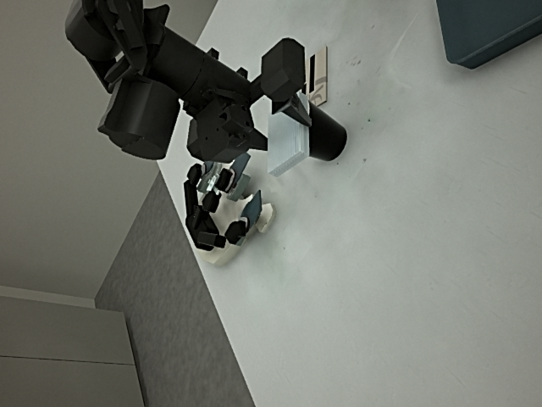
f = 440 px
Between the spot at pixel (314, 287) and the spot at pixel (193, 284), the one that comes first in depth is the spot at pixel (314, 287).
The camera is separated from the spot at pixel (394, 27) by 68 cm.
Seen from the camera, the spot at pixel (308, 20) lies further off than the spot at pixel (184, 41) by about 43 cm.
